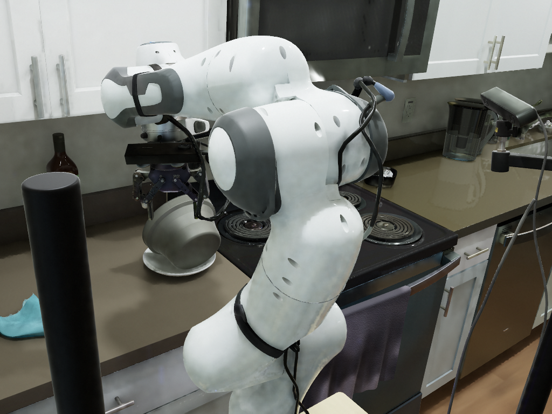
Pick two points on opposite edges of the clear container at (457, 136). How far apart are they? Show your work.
Real size ≈ 27.1 cm
Edge pixels: (468, 161), (473, 103)
Size in the image = √((473 − 468)² + (161 − 103)²) = 58 px
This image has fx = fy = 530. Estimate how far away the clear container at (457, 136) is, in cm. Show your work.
Depth = focal length × real size ÷ size in the image = 530 × 27.1 ÷ 58 = 247.6 cm
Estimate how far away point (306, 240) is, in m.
0.562
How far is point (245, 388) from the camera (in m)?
0.829
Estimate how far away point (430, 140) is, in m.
2.572
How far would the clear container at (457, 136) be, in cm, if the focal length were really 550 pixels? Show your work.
Depth = focal length × real size ÷ size in the image = 550 × 27.1 ÷ 58 = 257.0 cm
